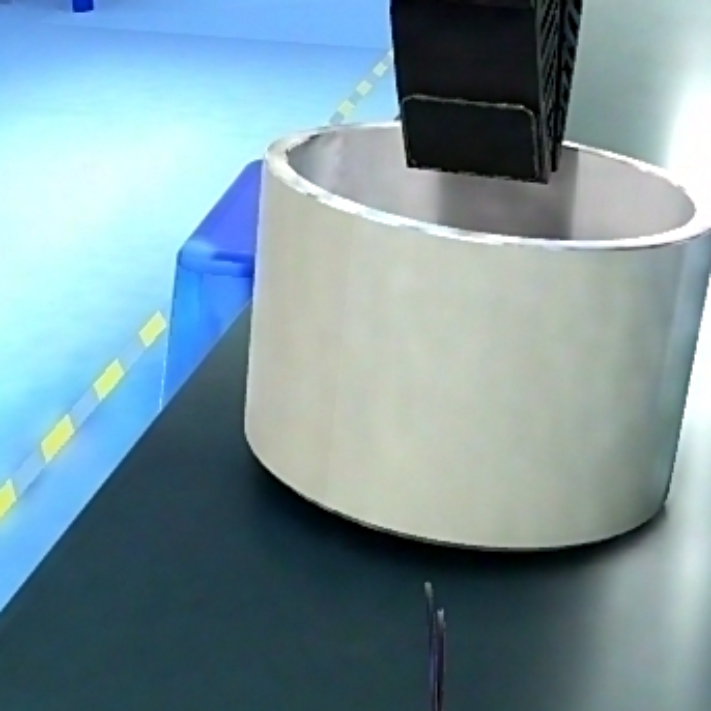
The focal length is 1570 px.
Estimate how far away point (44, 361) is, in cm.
211.9
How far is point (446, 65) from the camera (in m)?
0.28
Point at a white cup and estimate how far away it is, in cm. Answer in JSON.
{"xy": [386, 407], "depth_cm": 28.8}
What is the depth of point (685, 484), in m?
0.33
